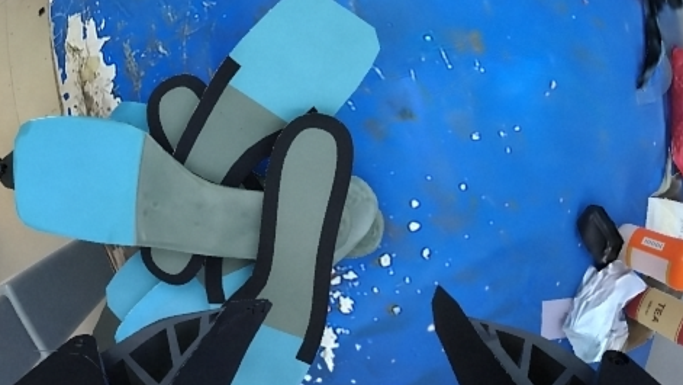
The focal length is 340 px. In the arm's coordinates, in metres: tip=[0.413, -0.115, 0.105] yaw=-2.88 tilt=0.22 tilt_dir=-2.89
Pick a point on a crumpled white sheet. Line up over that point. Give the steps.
Crumpled white sheet: at (590, 305)
Going straight down, the gripper lands at: (315, 231)
Error right in the picture ≈ 0.395 m
Error up in the picture ≈ -0.138 m
Picture right, in the arm's axes = (cos(yaw), sin(yaw)) = (cos(-2.88), sin(-2.88)) = (-0.966, -0.259)
Picture up, in the arm's axes = (-sin(yaw), cos(yaw)) = (0.259, -0.966)
Move = error right · picture right + error up · picture up = 0.395 · (-0.966, -0.259) + (-0.138) · (0.259, -0.966) = (-0.417, 0.031) m
Target = tip + move = (0.413, -0.115) + (-0.417, 0.031) = (-0.004, -0.084) m
Distance to move = √((-0.417)² + 0.031²) = 0.418 m
Already lined up (within 0.02 m)? 0.418 ≥ 0.02, so no
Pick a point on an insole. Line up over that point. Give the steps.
Insole: at (305, 66)
Going straight down, the gripper lands at: (315, 231)
Error right in the picture ≈ -0.009 m
Error up in the picture ≈ 0.105 m
Picture right, in the arm's axes = (cos(yaw), sin(yaw)) = (cos(-2.88), sin(-2.88)) = (-0.966, -0.259)
Picture up, in the arm's axes = (-sin(yaw), cos(yaw)) = (0.259, -0.966)
Move = error right · picture right + error up · picture up = -0.009 · (-0.966, -0.259) + 0.105 · (0.259, -0.966) = (0.036, -0.099) m
Target = tip + move = (0.413, -0.115) + (0.036, -0.099) = (0.449, -0.214) m
Distance to move = √(0.036² + (-0.099)²) = 0.105 m
Already lined up (within 0.02 m)? 0.105 ≥ 0.02, so no
